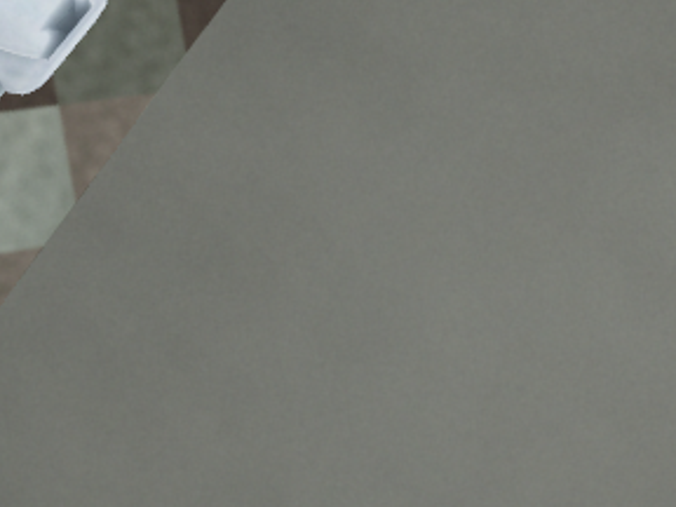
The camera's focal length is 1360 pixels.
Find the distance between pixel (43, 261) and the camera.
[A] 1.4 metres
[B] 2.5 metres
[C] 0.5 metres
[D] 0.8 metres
A
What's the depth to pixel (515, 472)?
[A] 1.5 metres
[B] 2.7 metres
A
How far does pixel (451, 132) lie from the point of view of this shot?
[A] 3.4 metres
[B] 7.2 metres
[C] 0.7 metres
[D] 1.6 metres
D
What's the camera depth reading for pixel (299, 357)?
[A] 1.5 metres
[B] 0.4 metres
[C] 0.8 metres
A
